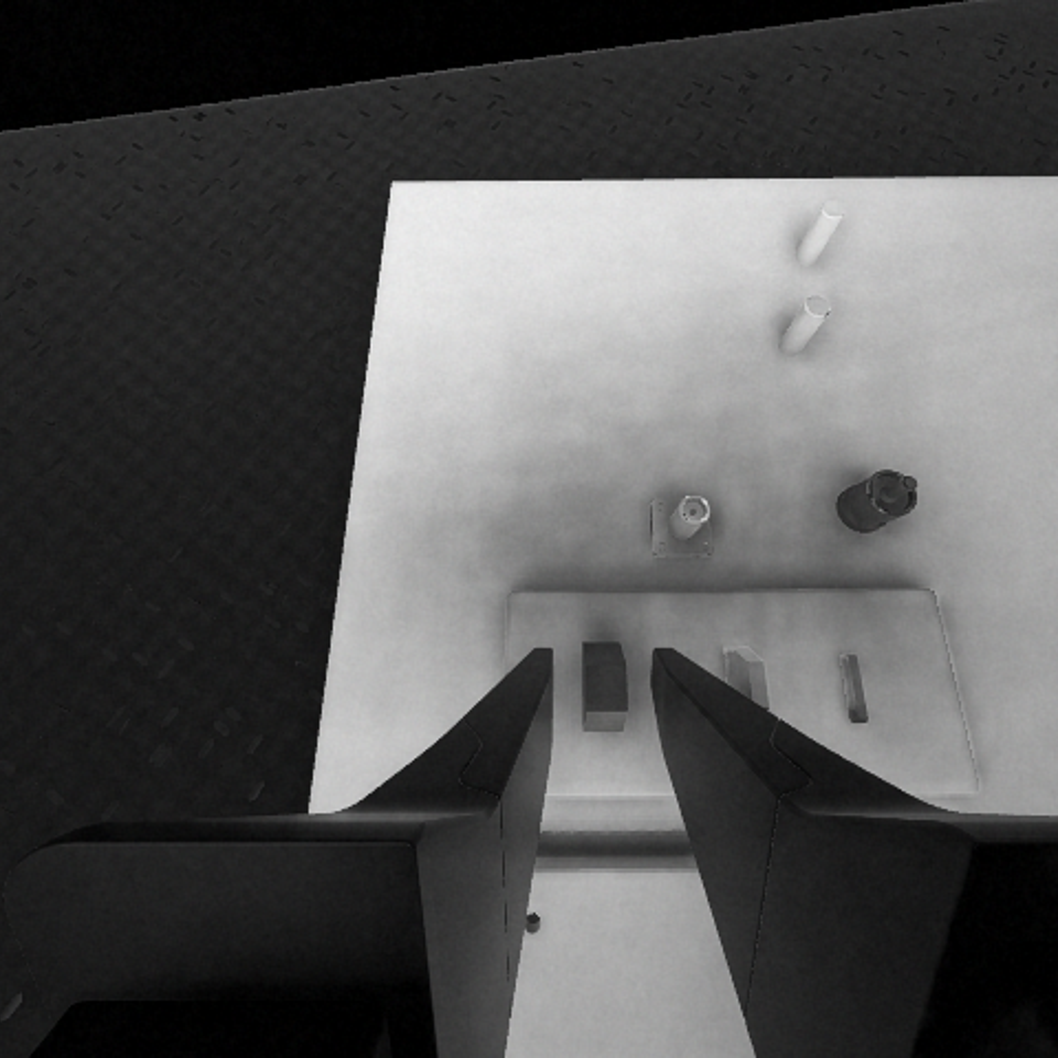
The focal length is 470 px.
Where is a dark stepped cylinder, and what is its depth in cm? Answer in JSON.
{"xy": [873, 505], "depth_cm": 12.8}
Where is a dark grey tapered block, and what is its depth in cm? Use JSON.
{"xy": [605, 688], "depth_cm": 10.6}
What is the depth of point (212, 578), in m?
0.146
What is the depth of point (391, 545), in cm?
14.1
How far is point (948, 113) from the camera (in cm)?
19.8
